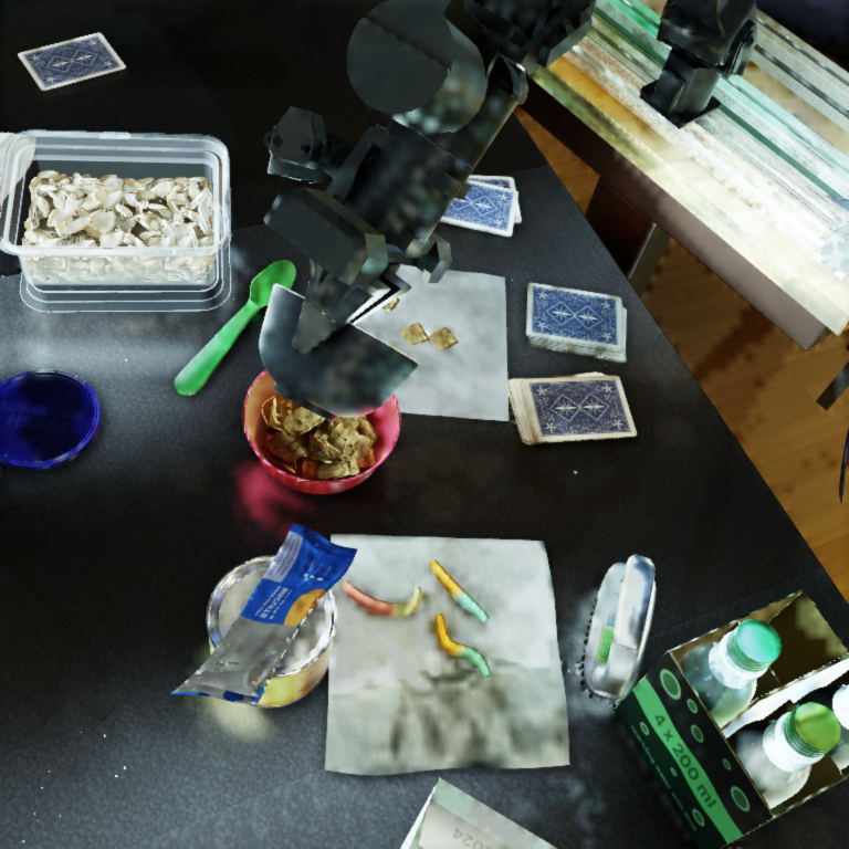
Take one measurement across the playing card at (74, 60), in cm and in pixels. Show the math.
Real size ≈ 8.7 cm
Edge pixels: (30, 72), (113, 50)
Apparent size = √((113 - 30)² + (72 - 50)²) = 86 px
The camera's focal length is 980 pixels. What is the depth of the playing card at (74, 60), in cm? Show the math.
Depth = focal length · real size / apparent size = 980 · 8.7 / 86 = 99.1 cm
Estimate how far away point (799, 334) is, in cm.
104.1
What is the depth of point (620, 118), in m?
1.084
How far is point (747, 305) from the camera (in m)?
1.976
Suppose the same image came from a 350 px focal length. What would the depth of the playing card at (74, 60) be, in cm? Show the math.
Depth = focal length · real size / apparent size = 350 · 8.7 / 86 = 35.4 cm
